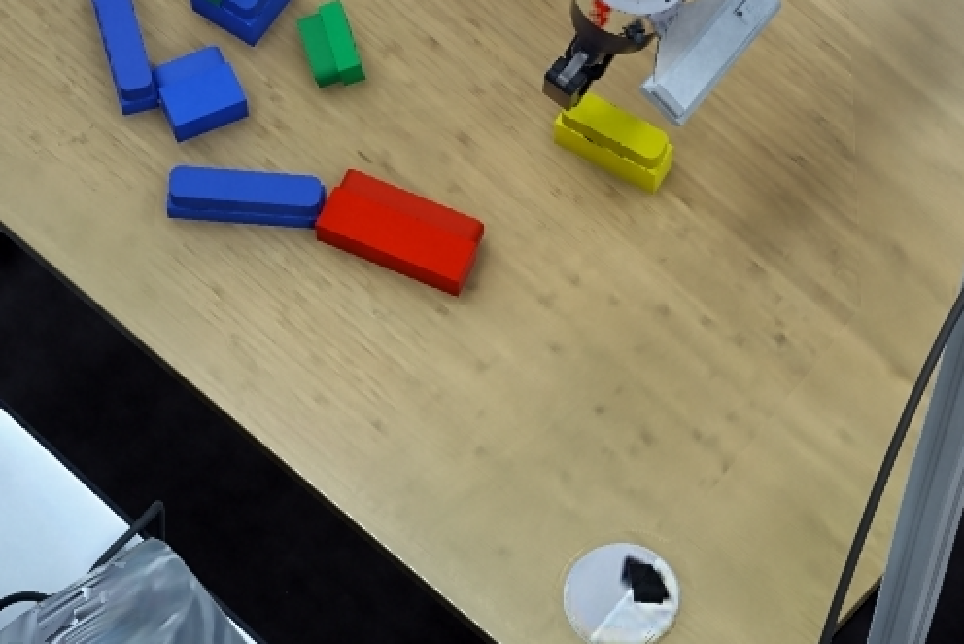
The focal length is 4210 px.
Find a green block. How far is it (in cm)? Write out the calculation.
Position in the image: (327, 65)
Opposite edges: (318, 12), (341, 81)
Size in pixels = √((341 - 318)² + (81 - 12)²) = 73 px
True size ≈ 6.2 cm
Depth = focal length · true size / size in pixels = 4210 · 6.2 / 73 = 357.6 cm
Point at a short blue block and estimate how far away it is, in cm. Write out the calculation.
Position in the image: (191, 78)
Opposite edges: (161, 107), (236, 78)
Size in pixels = √((236 - 161)² + (107 - 78)²) = 80 px
True size ≈ 6.6 cm
Depth = focal length · true size / size in pixels = 4210 · 6.6 / 80 = 347.3 cm
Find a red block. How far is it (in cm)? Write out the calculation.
Position in the image: (397, 232)
Opposite edges: (326, 201), (476, 261)
Size in pixels = √((476 - 326)² + (261 - 201)²) = 162 px
True size ≈ 13.2 cm
Depth = focal length · true size / size in pixels = 4210 · 13.2 / 162 = 343.0 cm
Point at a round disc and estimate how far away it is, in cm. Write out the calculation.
Position in the image: (593, 598)
Opposite edges: (566, 598), (678, 598)
Size in pixels = 678 - 566 = 112 px
True size ≈ 8.9 cm
Depth = focal length · true size / size in pixels = 4210 · 8.9 / 112 = 334.5 cm
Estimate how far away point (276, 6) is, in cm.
352.0
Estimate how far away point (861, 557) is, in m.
3.381
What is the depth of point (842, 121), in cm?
353.0
